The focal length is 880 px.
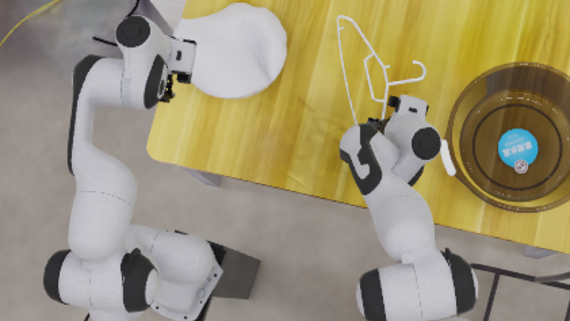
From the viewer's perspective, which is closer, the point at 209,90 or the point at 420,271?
the point at 420,271

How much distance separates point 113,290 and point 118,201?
0.165 metres

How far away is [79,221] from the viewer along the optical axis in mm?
1596

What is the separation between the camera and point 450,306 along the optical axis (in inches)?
61.90

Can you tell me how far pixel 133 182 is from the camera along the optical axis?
1.657m

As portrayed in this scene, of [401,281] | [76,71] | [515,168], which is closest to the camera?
[401,281]

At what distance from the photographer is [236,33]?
2.377 metres

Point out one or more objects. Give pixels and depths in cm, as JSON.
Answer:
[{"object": "dark translucent basin", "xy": [511, 111], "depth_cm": 231.3}]

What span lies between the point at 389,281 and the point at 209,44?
100.5cm

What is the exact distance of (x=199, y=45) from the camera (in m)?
2.340

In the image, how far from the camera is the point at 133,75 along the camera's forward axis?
1.714 meters

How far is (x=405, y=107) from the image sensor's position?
2000mm

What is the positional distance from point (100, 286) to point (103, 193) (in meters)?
0.173

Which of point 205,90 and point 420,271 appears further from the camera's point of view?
point 205,90

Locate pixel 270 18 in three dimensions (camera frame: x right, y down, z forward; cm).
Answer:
(-4.0, -38.4, 237.4)

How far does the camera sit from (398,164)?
6.207ft

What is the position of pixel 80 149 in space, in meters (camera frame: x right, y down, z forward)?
(-0.387, -0.021, 1.670)

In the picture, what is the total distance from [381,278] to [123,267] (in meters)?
0.470
